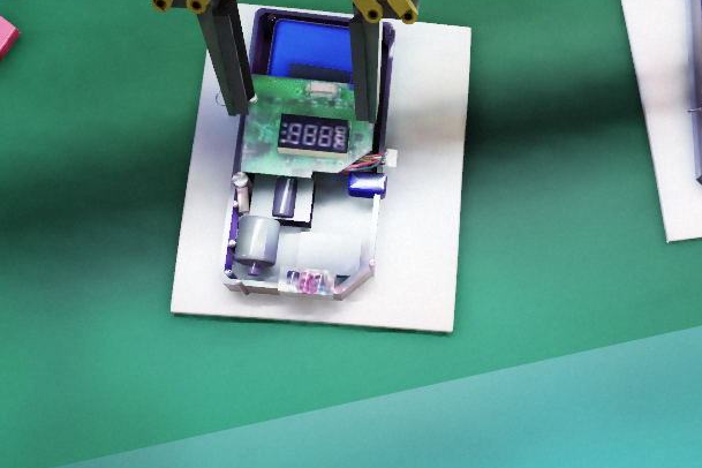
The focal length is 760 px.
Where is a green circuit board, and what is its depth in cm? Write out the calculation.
Position in the image: (291, 111)
Endpoints: (245, 122), (373, 134)
Size in the image = sqrt((373 - 245)**2 + (134 - 122)**2) = 129 px
Real size ~ 8.4 cm
Depth = focal length * real size / size in the image = 760 * 8.4 / 129 = 49.5 cm
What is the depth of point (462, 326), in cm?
53.8
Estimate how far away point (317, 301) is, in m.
0.525
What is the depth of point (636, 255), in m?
0.562
